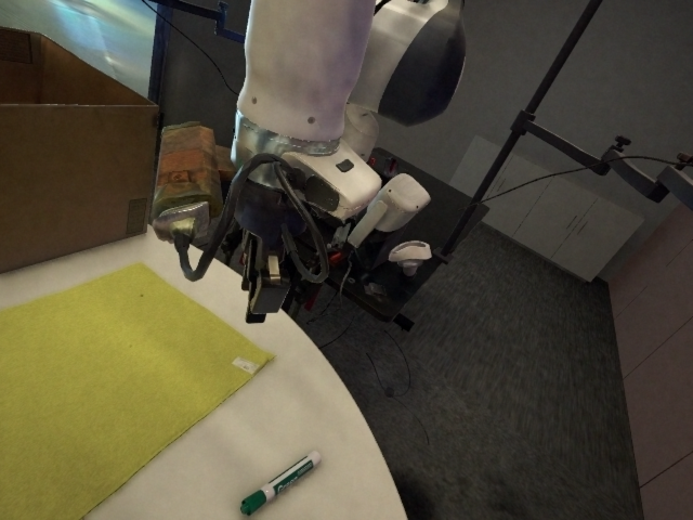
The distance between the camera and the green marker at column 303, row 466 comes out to 52 cm.
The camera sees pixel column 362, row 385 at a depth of 167 cm.
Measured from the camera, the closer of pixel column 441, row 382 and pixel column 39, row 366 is pixel column 39, row 366.
